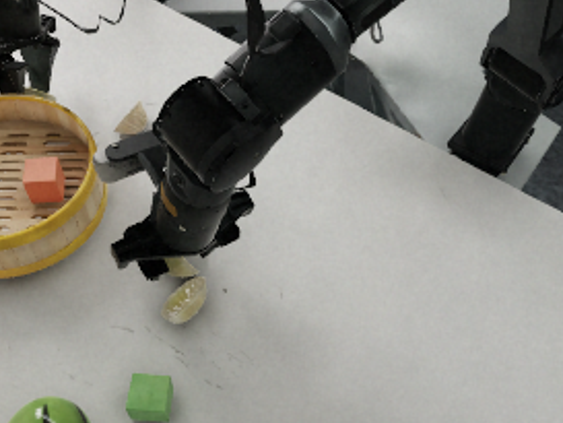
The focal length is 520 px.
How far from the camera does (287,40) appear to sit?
33.2 centimetres

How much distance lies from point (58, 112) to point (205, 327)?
12.51 inches

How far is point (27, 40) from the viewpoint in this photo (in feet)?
2.00

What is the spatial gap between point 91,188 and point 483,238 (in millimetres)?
449

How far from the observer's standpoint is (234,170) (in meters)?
0.34

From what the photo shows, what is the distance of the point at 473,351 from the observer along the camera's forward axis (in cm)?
54.2

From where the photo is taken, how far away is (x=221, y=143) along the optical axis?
33.1cm

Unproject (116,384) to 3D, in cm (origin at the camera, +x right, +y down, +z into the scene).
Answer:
(-16.2, 16.8, 47.8)

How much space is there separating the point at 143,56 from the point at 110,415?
1.729ft

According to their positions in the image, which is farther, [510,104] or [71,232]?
[510,104]

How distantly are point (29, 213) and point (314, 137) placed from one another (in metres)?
0.37

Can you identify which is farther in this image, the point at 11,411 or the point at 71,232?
the point at 71,232

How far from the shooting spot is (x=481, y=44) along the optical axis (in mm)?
902

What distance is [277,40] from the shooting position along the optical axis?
334 mm

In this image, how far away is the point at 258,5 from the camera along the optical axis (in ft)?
0.94

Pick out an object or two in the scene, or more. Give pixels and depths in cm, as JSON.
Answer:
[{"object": "salmon pink cube", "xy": [48, 172], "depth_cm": 55.0}, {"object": "green cube", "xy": [143, 386], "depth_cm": 44.7}, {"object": "yellow green dumpling", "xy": [182, 310], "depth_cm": 51.1}]

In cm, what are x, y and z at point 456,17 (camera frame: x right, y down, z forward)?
(28.3, -31.6, 94.2)
